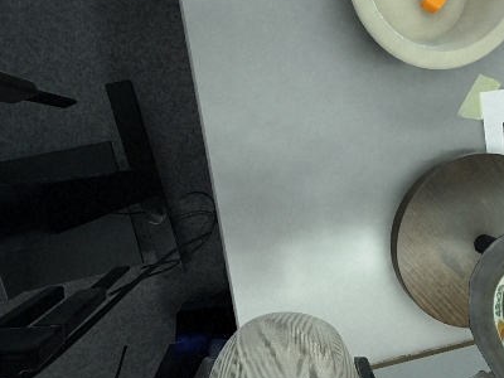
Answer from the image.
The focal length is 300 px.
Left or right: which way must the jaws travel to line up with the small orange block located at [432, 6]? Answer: For the small orange block located at [432, 6], it's right.
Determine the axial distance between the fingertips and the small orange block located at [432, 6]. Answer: I'd say 8.8 cm.
